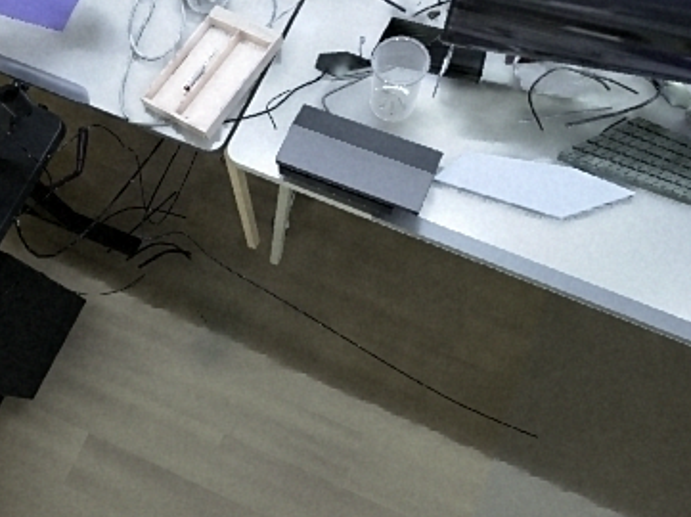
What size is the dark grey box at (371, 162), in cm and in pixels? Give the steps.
Actual size: about 30.0 cm
Edges: (289, 131), (430, 184)
Size in pixels = sqrt((430 - 289)^2 + (184 - 131)^2) = 151 px
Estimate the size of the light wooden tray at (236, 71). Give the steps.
Actual size: about 28.3 cm
Edges: (173, 120), (250, 20)
Size in pixels = sqrt((250 - 173)^2 + (120 - 20)^2) = 126 px
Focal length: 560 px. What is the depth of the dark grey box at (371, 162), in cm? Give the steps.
Distance from the camera = focal length * actual size / size in pixels = 560 * 30.0 / 151 = 111.3 cm
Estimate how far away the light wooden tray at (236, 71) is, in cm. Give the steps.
Distance from the camera = focal length * actual size / size in pixels = 560 * 28.3 / 126 = 125.8 cm
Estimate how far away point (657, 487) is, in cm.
163.8
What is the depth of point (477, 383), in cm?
173.9
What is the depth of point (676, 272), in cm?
107.4
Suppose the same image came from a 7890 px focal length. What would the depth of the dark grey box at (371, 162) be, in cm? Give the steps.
Distance from the camera = focal length * actual size / size in pixels = 7890 * 30.0 / 151 = 1567.5 cm
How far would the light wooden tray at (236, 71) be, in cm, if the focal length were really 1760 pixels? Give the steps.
Distance from the camera = focal length * actual size / size in pixels = 1760 * 28.3 / 126 = 395.3 cm
